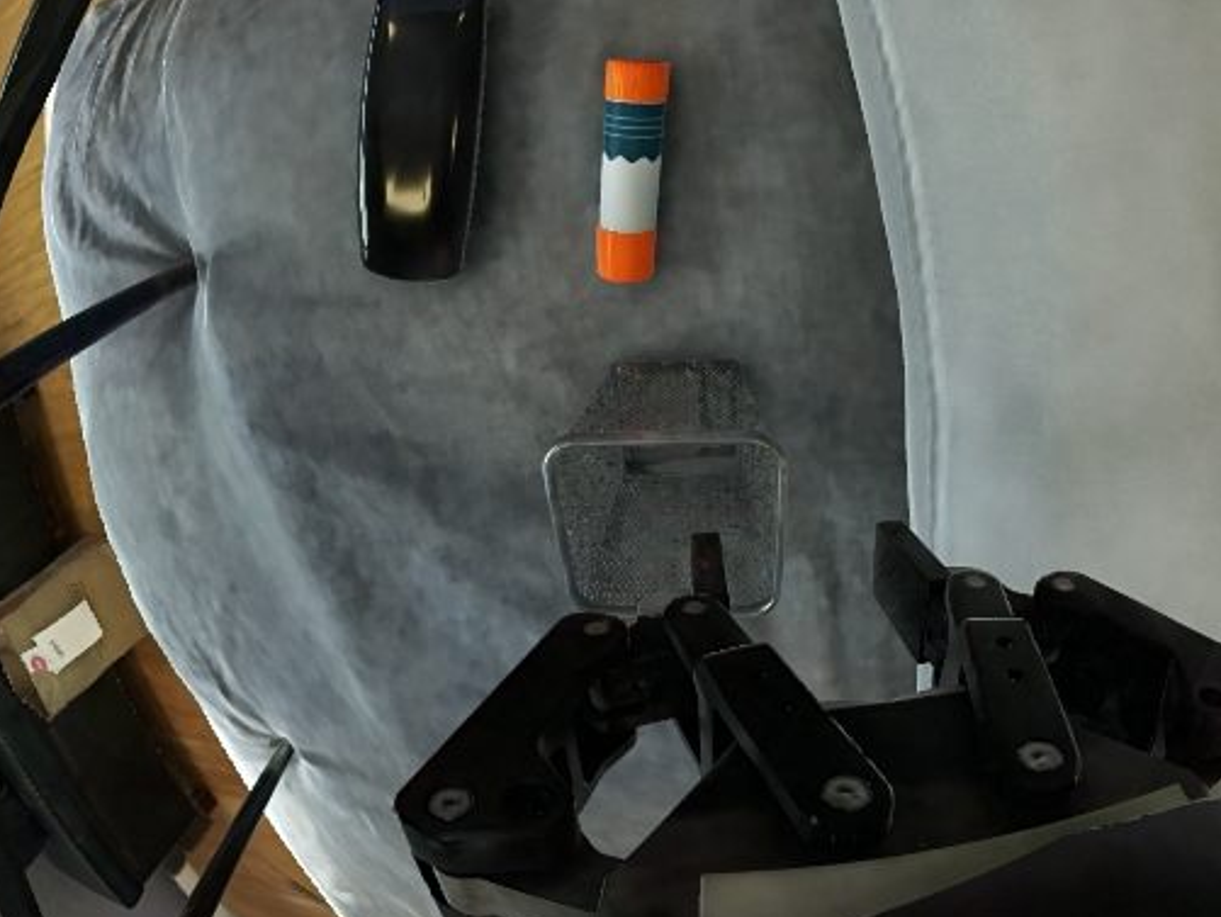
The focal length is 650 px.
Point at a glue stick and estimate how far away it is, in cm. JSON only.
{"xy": [638, 117], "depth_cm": 25.6}
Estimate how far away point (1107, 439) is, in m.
0.154
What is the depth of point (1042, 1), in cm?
11.9
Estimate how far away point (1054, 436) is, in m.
0.165
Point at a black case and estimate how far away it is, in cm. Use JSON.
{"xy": [412, 186], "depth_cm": 28.0}
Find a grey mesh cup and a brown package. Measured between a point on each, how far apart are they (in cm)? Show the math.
Grey mesh cup: at (677, 436), depth ≈ 24.6 cm
Brown package: at (40, 621), depth ≈ 74.4 cm
Offset in the image plane ≈ 125.2 cm
Depth offset = 74.4 - 24.6 = 49.8 cm
Straight-line distance = √(offset in the image plane² + depth offset²) = √(125.2² + 49.8²) = 134.7 cm
